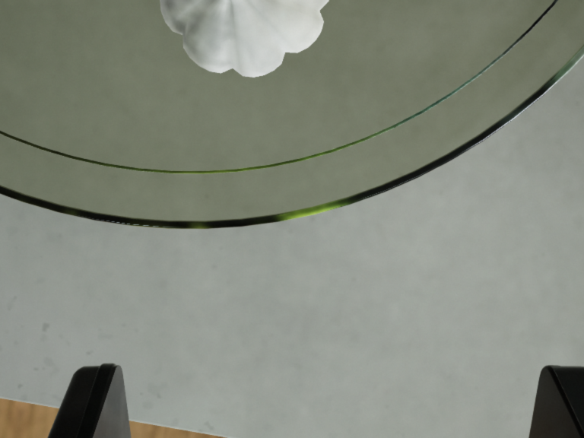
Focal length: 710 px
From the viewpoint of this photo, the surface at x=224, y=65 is 18.9 cm away.
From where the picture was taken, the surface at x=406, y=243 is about 32.7 cm away.
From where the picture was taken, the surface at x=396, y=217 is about 32.5 cm away.
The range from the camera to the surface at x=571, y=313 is 33.2 cm.
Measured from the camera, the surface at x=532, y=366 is 33.4 cm away.
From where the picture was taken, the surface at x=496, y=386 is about 33.5 cm away.
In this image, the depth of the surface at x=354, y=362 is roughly 33.2 cm.
